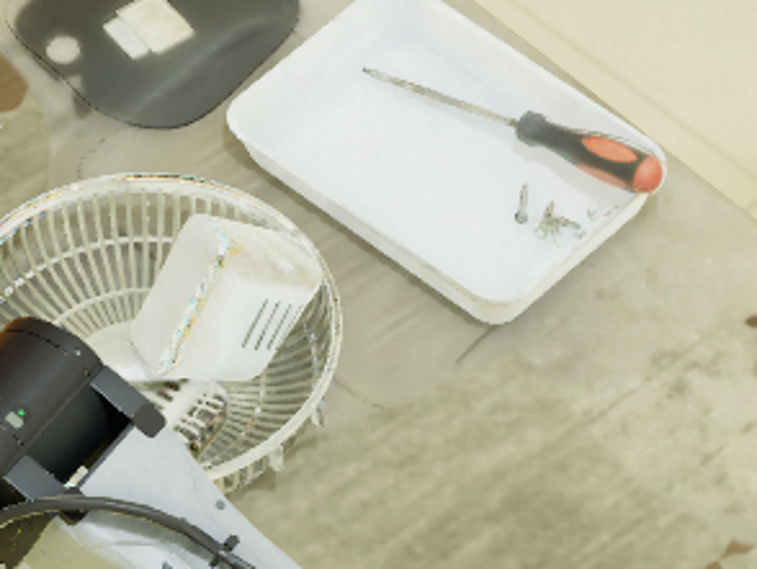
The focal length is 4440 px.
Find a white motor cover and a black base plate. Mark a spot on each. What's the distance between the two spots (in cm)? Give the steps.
White motor cover: pixel (235, 307), depth ≈ 234.1 cm
Black base plate: pixel (166, 19), depth ≈ 256.8 cm
Offset in the image plane ≈ 16.0 cm
Depth offset = 256.8 - 234.1 = 22.7 cm
Distance = √(offset in the image plane² + depth offset²) = √(16.0² + 22.7²) = 27.8 cm
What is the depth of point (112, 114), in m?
2.517
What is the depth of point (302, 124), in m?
2.517
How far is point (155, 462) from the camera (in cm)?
167.3
